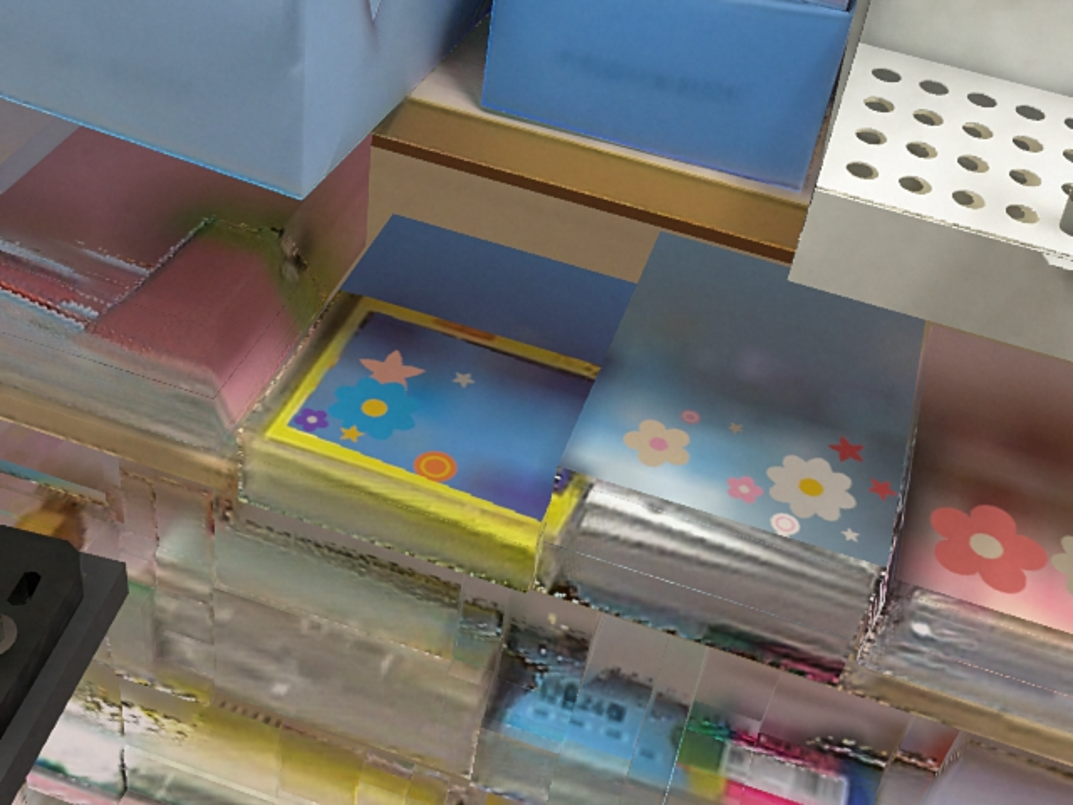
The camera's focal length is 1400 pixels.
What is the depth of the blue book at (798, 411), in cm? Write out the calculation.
True size ~ 15.6 cm
Edge pixels: (607, 352), (906, 445)
Apparent size = sqrt((906 - 607)**2 + (445 - 352)**2) = 313 px
Depth = focal length * true size / apparent size = 1400 * 15.6 / 313 = 69.8 cm
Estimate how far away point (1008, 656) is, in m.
0.662
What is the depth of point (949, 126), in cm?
52.1
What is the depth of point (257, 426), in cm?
69.5
